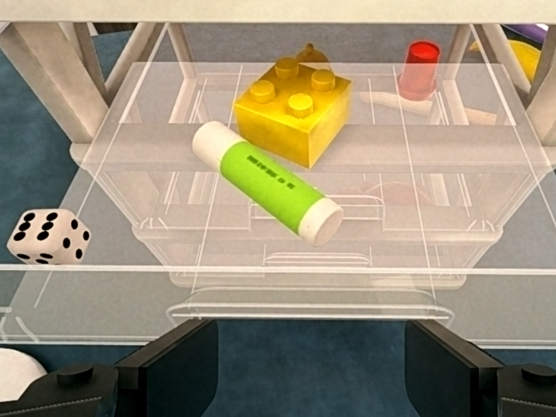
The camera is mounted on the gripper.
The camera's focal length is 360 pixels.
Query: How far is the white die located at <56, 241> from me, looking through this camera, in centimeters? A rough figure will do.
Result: It's 12 centimeters away.
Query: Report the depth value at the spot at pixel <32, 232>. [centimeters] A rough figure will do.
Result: It's 12 centimeters away.
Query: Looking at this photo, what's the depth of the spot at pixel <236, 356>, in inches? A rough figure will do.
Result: Roughly 9 inches from the viewpoint.
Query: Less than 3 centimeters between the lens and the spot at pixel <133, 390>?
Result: nope
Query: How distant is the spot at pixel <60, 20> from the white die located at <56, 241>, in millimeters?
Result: That's roughly 65 millimeters.
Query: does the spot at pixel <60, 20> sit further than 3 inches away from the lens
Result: yep
